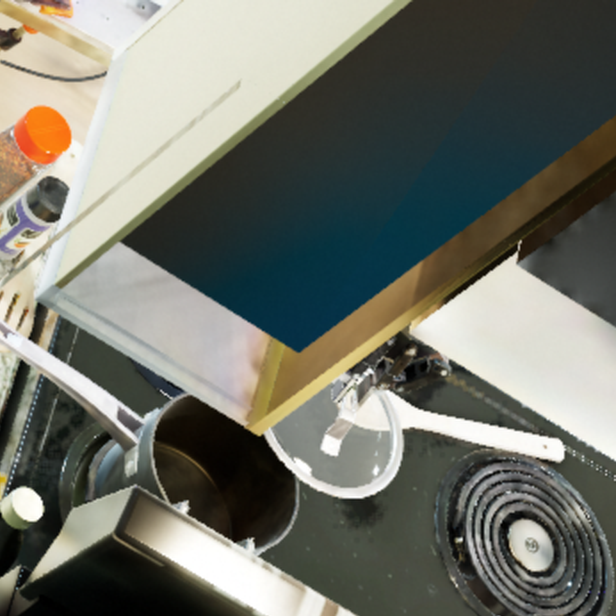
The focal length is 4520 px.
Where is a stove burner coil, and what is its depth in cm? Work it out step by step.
Position in the image: (526, 549)
Endpoints: (458, 484), (594, 604)
Apparent size = √((594 - 458)² + (604 - 484)²) = 181 px
True size ≈ 19.7 cm
Depth = focal length × true size / apparent size = 4520 × 19.7 / 181 = 492.0 cm
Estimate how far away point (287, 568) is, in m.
4.624
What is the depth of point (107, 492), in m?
4.468
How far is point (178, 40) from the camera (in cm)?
391.2
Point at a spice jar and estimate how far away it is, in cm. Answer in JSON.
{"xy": [2, 180], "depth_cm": 459.1}
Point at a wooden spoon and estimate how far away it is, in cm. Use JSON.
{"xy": [515, 444], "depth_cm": 488.7}
